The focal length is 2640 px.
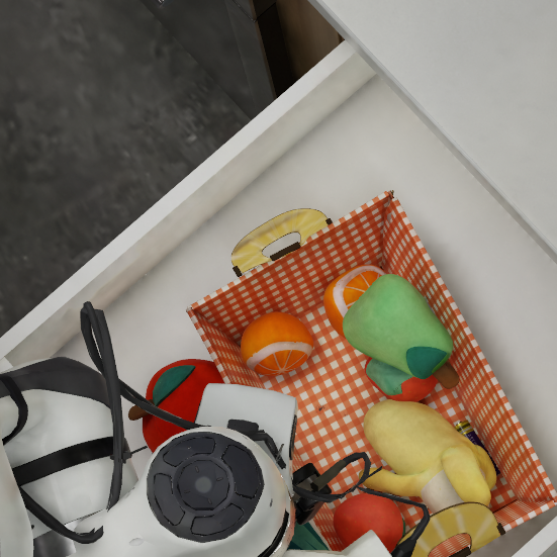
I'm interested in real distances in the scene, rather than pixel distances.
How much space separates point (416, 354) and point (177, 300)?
0.726 feet

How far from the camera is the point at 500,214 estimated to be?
2093mm

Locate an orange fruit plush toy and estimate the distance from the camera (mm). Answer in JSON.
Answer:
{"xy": [276, 351], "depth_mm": 2023}

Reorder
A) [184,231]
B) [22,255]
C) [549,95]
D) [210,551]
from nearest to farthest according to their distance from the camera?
[210,551], [549,95], [184,231], [22,255]

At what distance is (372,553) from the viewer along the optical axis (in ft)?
5.766

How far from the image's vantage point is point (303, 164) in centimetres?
211.4

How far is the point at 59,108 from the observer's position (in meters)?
2.896

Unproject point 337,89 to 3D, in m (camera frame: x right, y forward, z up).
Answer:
(0.046, 2.080, 0.149)

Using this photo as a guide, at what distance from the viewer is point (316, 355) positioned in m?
2.073

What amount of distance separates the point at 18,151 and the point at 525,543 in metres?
1.035

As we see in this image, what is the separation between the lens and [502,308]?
207.6 cm

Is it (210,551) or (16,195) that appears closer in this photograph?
(210,551)

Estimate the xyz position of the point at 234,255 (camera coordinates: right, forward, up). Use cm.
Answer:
(-3.4, 199.8, 1.8)

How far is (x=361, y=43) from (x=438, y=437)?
30.3 cm

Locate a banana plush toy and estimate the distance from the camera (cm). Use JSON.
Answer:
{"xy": [431, 441], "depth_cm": 199.8}

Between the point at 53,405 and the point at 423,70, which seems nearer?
the point at 53,405

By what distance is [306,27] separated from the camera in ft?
7.316

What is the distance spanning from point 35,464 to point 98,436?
0.150ft

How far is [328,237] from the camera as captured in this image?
200.0cm

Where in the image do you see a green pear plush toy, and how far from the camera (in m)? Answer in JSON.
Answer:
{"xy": [395, 305], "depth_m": 1.975}
